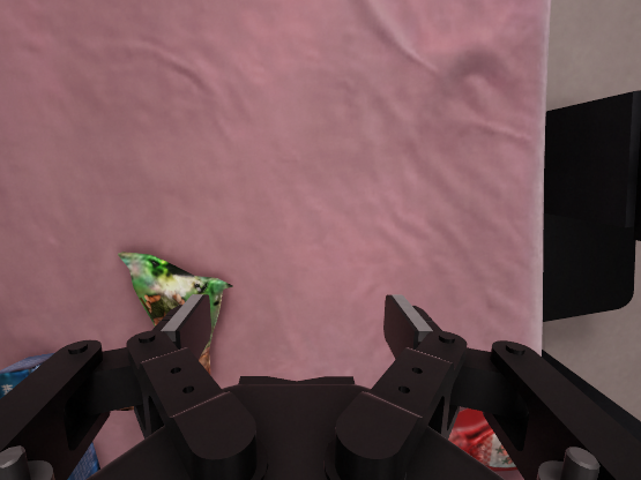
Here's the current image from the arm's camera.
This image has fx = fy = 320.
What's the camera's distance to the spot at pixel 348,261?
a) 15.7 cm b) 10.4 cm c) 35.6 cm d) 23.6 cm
c) 35.6 cm
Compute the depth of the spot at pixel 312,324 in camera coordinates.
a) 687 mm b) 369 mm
b) 369 mm
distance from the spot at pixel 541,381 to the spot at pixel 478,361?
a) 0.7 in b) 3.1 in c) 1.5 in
a) 0.7 in
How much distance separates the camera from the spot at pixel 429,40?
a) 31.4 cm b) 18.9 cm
a) 31.4 cm
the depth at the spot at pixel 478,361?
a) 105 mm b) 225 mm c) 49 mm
a) 105 mm
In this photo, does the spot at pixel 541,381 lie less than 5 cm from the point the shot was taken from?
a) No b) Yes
a) No
